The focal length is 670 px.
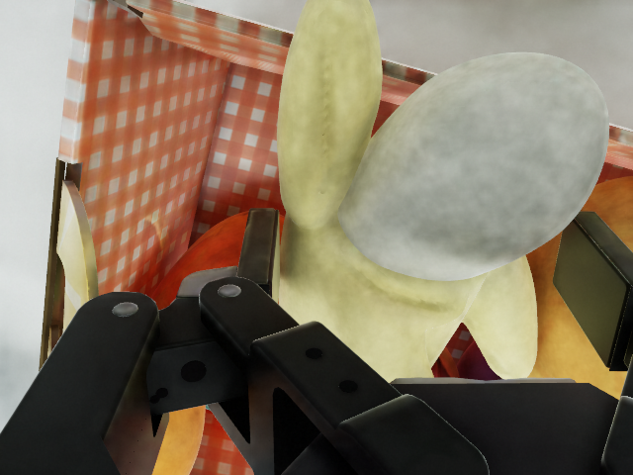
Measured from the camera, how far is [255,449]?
0.374ft

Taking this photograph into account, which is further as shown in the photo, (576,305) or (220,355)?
(576,305)

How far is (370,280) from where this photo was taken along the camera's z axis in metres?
0.15

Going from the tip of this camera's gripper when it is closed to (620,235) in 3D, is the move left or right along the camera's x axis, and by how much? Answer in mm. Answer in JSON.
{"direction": "right", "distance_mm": 55}

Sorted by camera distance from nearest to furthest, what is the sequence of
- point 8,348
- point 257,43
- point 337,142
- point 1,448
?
point 1,448 < point 337,142 < point 257,43 < point 8,348

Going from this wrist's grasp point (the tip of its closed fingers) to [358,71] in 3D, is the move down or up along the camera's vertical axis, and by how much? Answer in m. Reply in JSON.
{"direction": "up", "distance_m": 0.033}

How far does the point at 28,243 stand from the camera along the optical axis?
29.7 centimetres

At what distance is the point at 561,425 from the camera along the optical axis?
0.313 ft

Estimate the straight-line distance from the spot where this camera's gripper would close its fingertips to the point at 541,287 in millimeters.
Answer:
43

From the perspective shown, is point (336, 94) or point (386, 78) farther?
point (386, 78)

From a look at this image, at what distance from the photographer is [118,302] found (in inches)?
4.71

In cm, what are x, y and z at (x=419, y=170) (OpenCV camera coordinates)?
(2.1, -1.4, 13.6)

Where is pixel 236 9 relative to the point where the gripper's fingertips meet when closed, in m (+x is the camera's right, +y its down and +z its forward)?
(-0.056, -0.085, 0.077)

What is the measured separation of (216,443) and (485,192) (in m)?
0.18

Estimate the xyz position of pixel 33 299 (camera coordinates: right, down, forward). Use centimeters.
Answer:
(-13.2, 2.9, 31.0)

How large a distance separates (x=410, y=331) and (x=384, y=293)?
0.01m

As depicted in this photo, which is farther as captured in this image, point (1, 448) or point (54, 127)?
point (54, 127)

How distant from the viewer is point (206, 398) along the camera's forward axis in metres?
0.12

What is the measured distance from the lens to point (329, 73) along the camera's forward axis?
0.14 m

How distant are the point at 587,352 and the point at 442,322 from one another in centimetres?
5.2

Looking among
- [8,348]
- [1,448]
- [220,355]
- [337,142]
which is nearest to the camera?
[1,448]

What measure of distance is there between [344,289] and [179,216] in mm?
124

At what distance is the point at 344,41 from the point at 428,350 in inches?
3.13

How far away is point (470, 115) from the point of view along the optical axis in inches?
5.12

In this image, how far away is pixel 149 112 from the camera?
20.6 cm

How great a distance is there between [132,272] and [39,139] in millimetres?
84

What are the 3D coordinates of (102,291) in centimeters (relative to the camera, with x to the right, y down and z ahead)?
(-7.0, 1.8, 21.7)
